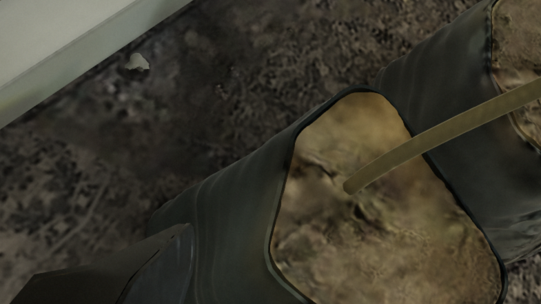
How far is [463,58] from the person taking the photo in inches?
15.27

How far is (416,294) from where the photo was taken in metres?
0.30

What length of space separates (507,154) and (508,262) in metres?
0.11

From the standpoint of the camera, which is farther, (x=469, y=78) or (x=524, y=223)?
(x=524, y=223)

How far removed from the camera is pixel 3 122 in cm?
40.5

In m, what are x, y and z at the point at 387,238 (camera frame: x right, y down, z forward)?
(0.042, 0.031, 0.311)

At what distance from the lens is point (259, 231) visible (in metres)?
0.31

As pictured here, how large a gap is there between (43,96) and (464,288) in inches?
8.69

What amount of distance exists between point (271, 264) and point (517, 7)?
0.581 ft

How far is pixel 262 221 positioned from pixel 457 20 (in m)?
0.16

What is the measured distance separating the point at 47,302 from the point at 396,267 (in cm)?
22.5

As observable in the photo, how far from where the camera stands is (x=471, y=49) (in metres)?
0.38

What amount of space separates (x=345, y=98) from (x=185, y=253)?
215 millimetres

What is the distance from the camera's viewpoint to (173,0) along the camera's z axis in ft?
1.47

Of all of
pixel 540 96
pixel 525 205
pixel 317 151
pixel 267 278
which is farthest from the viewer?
pixel 525 205

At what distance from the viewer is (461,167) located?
0.39m

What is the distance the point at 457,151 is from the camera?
15.36 inches

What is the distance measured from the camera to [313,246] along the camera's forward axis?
0.30 m

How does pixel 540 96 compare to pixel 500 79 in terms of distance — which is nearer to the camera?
pixel 540 96

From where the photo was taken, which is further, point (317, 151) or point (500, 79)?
point (500, 79)

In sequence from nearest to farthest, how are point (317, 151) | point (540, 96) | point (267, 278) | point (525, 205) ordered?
point (540, 96) → point (267, 278) → point (317, 151) → point (525, 205)

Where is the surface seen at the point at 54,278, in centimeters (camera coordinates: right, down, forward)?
(-2.4, 1.4, 9.9)

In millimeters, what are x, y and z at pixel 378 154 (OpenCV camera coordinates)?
(41, 1, 327)
